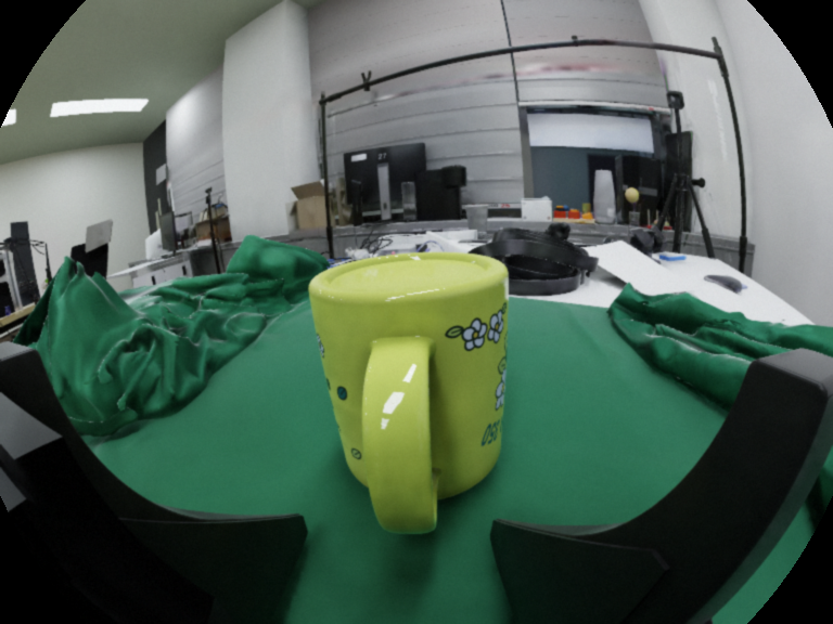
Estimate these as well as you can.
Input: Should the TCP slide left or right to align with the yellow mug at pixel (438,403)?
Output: right
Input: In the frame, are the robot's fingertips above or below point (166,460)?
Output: below
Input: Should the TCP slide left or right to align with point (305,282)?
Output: left
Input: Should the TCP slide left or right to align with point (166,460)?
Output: left
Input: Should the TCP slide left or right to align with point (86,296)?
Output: left
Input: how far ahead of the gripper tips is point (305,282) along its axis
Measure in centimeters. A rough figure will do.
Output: 37
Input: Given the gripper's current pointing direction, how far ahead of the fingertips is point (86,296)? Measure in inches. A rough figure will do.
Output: 3
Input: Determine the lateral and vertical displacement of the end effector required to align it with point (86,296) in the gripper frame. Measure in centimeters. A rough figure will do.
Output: left by 28, up by 9
